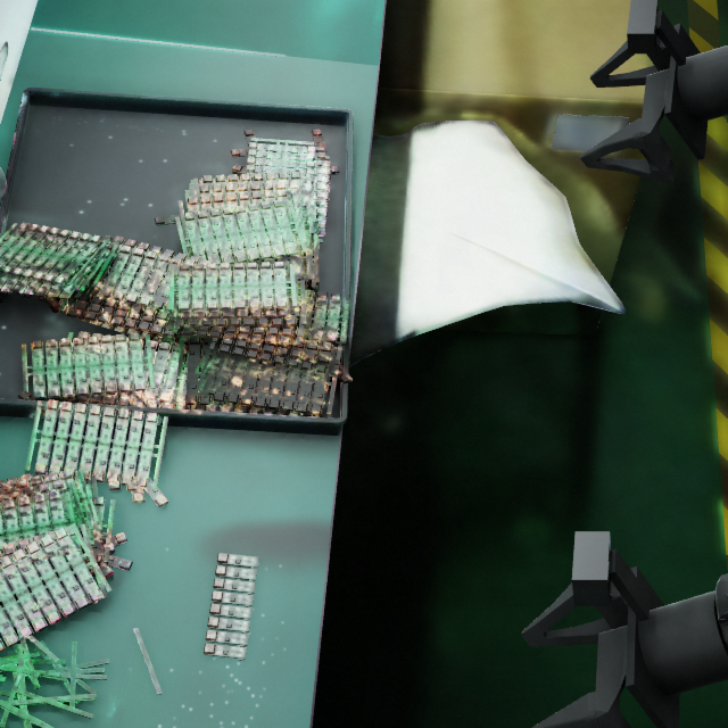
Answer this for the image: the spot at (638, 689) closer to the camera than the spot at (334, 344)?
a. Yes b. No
a.
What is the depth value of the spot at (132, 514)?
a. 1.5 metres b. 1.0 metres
a.
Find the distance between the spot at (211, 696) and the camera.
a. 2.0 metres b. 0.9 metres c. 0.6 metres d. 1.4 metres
d.
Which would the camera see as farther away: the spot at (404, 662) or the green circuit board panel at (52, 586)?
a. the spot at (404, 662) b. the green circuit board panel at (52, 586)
a.
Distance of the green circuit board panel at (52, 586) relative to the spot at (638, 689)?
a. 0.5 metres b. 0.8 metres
a.
